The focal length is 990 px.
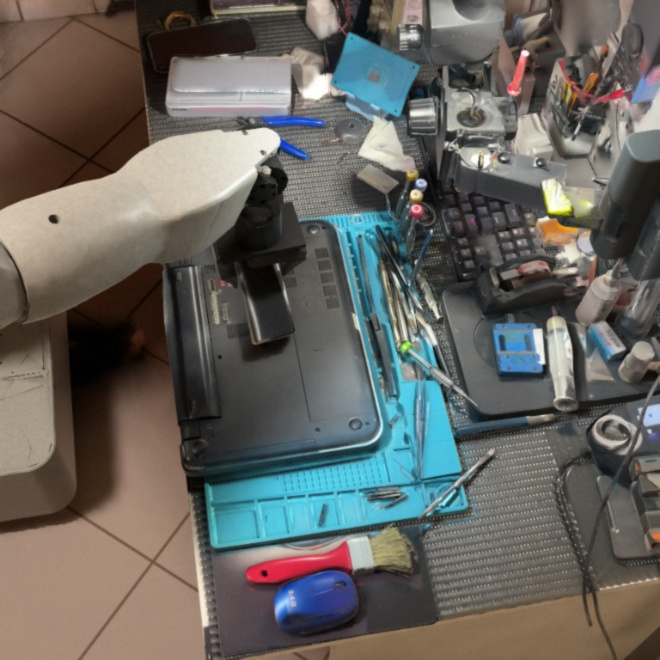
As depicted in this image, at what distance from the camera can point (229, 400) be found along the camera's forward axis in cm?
119.3

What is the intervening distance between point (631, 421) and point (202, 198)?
573mm

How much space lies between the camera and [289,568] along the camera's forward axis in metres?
1.102

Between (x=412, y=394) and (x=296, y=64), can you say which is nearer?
(x=412, y=394)

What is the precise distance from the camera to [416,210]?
1.242 meters

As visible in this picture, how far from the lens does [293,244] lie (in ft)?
3.840

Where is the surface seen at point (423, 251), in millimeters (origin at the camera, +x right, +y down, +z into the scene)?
(116, -98, 1237)

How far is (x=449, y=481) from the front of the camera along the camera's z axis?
3.845 feet

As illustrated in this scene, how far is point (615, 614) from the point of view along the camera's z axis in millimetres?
1356

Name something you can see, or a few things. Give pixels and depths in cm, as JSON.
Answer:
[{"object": "blue rectangular plate", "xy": [369, 72], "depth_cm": 144.3}, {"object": "red handled brush", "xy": [280, 571], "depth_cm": 110.0}, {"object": "laptop battery", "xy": [198, 388], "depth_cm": 119.4}, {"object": "blue wireless mouse", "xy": [292, 608], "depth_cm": 105.3}, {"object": "black tape dispenser", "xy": [535, 280], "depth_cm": 126.8}, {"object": "light grey box", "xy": [225, 93], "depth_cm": 145.9}]

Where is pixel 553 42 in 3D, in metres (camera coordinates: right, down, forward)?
(0.328, -0.422, 1.459)

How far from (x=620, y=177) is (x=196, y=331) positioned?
1.759 feet

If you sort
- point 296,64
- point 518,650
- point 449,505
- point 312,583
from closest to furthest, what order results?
point 312,583, point 449,505, point 518,650, point 296,64

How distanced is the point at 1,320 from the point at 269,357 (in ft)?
1.440

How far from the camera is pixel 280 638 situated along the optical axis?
1.072 meters

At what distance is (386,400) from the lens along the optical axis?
1.231m

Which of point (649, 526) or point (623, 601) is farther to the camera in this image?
point (623, 601)

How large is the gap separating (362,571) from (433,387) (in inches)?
9.85
